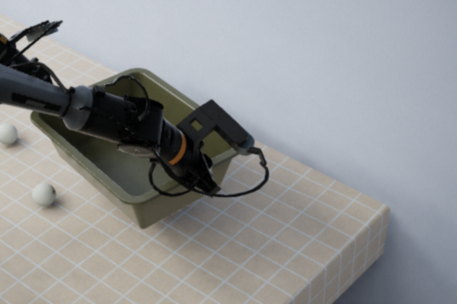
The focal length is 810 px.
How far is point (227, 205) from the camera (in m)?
1.39
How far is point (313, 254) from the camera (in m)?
1.29
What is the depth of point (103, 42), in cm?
169.5
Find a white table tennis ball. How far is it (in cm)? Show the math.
Pixel: (42, 199)
Opposite edges: (32, 194), (56, 194)
Apparent span = 56 - 32 = 24 px
Real span ≈ 3.9 cm
Distance = focal length * real span / apparent span = 810 * 3.9 / 24 = 131.6 cm
